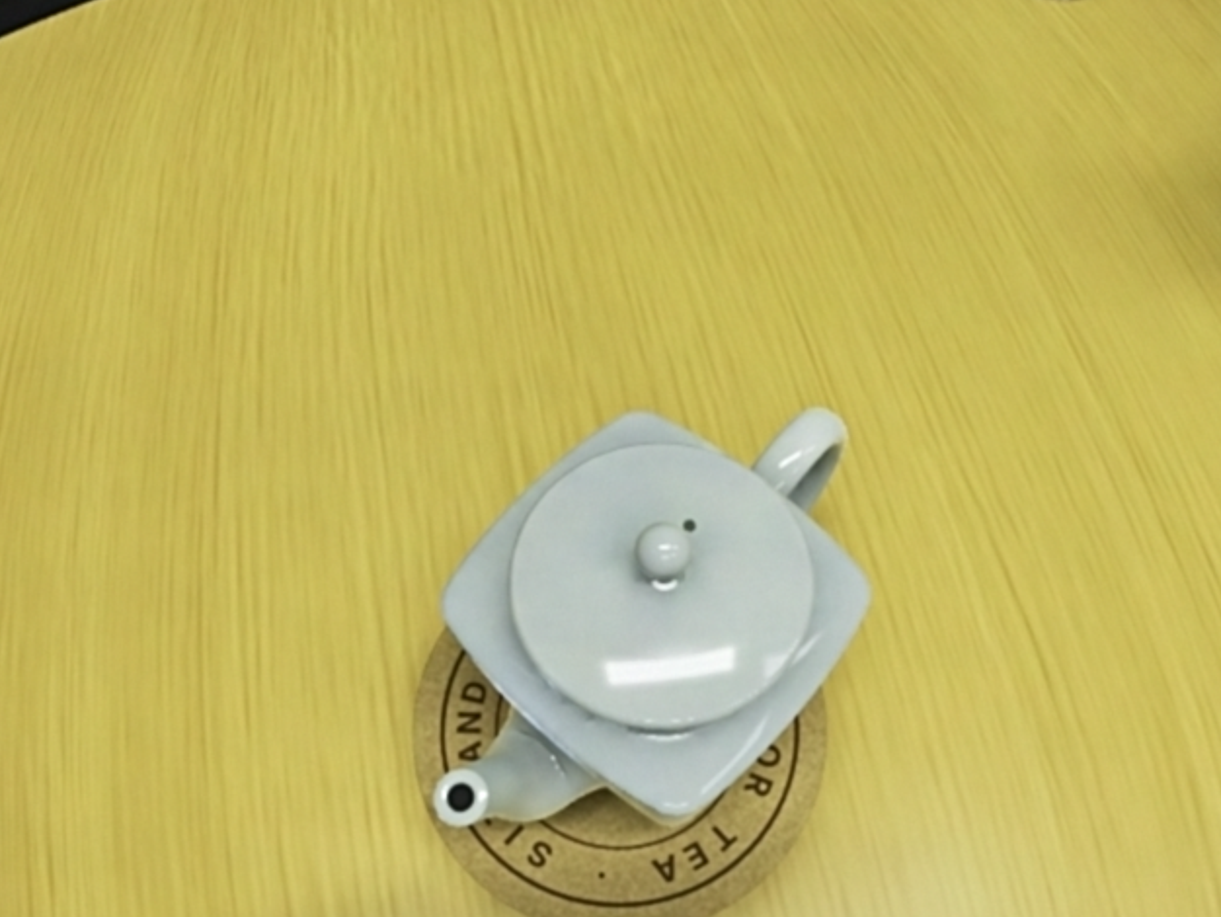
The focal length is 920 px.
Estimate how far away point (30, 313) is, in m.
0.272
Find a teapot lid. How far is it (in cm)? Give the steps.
Location: (687, 629)
Endpoints: (507, 586), (814, 586)
Apparent size = 814 − 507 = 307 px
Actual size ≈ 5.1 cm
Depth = focal length × actual size ÷ apparent size = 920 × 5.1 ÷ 307 = 15.3 cm
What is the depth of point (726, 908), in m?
0.201
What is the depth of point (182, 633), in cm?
22.8
